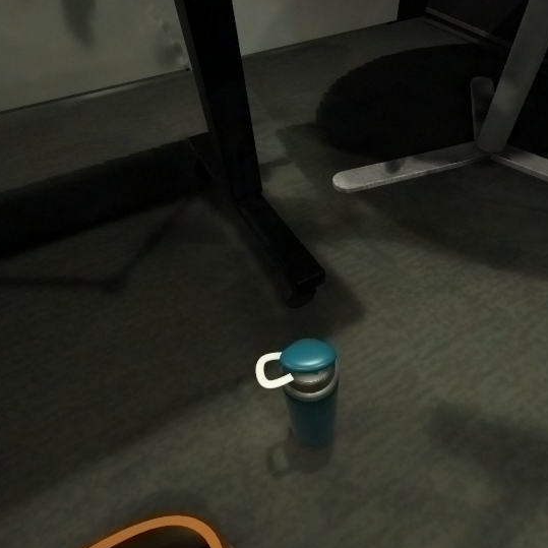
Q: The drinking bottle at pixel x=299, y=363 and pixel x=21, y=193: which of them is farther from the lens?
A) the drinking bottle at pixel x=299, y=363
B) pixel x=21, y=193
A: B) pixel x=21, y=193
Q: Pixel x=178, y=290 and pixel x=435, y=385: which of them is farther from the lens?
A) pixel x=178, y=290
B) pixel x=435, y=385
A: A) pixel x=178, y=290
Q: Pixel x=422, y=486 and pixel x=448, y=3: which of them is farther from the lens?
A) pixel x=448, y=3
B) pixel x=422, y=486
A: A) pixel x=448, y=3
